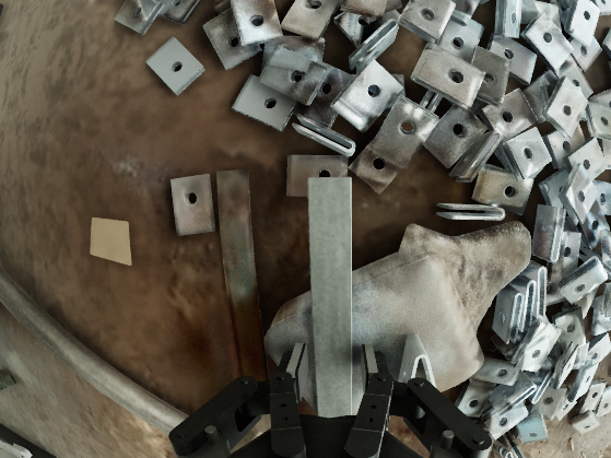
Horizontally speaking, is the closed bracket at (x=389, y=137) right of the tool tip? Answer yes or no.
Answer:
Yes.
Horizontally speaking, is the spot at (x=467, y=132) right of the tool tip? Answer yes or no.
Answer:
Yes.
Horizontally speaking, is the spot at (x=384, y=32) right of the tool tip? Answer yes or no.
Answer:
Yes.
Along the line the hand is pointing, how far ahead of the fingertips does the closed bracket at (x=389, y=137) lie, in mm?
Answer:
29
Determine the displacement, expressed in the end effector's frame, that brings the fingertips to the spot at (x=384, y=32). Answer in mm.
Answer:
34 right, then 217 up, then 30 forward
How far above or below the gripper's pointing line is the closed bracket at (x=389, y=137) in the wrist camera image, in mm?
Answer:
140 up
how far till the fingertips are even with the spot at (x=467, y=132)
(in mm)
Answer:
37
